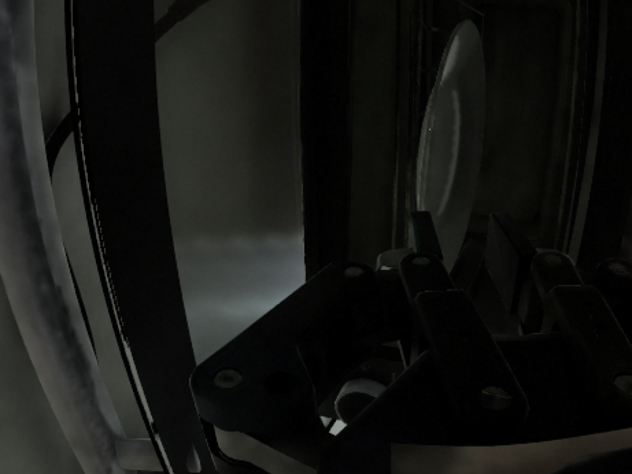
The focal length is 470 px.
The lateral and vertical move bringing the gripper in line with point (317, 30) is 2.4 in left and 3.0 in up.
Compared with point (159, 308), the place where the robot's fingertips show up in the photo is higher.
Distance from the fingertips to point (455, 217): 7.0 in.
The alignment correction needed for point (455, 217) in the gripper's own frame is 1.3 in right and 2.3 in down.
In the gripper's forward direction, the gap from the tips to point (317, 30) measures 4.0 in.
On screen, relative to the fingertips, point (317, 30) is higher.
